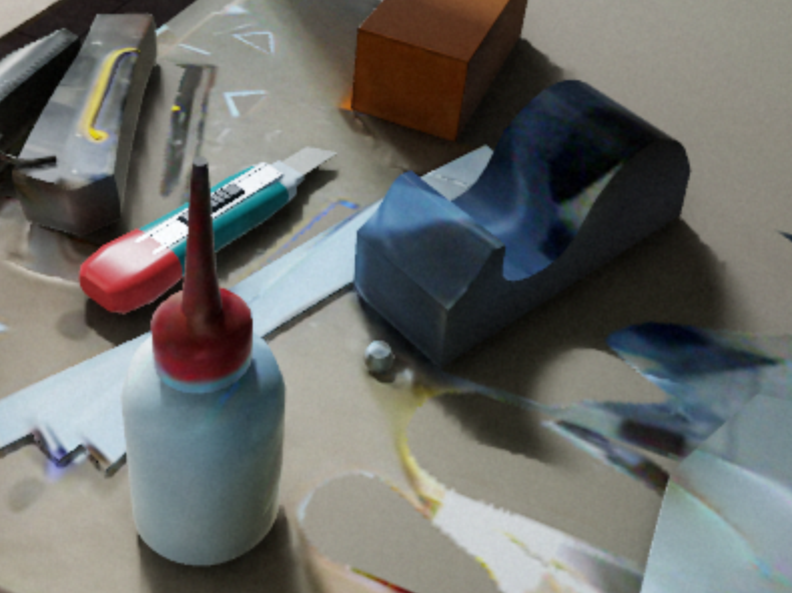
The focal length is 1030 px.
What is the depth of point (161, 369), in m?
0.320
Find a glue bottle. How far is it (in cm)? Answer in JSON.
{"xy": [187, 463], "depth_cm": 32.6}
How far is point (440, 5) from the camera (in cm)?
59.6
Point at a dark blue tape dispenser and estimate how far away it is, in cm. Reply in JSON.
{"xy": [604, 181], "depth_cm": 47.5}
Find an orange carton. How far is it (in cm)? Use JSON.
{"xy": [446, 51], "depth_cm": 55.8}
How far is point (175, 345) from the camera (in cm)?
31.2
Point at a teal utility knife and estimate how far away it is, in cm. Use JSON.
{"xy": [139, 271], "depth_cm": 45.0}
